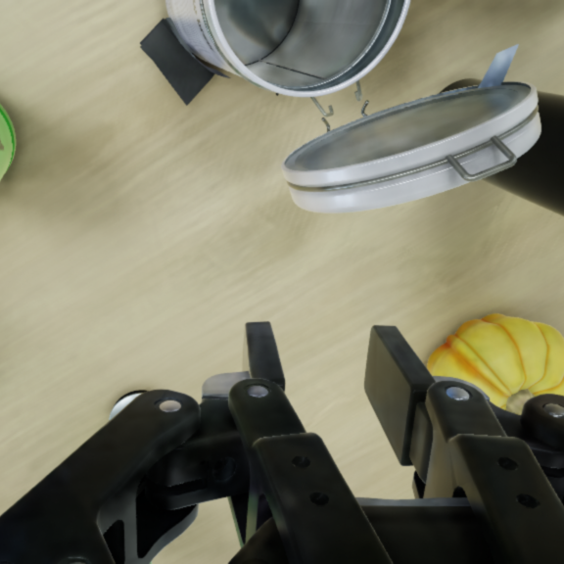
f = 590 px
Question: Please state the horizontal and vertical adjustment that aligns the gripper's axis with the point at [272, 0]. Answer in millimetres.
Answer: 10 right, 120 up

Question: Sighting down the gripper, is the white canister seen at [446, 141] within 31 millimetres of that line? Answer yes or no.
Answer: No.

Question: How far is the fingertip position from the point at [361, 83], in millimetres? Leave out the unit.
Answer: 303

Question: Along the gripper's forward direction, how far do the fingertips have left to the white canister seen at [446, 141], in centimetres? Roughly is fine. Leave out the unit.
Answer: 3

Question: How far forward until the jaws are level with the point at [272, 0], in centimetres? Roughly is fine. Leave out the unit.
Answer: 27

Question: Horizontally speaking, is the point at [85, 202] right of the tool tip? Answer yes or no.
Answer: No.

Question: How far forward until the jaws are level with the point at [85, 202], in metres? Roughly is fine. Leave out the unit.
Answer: 0.26

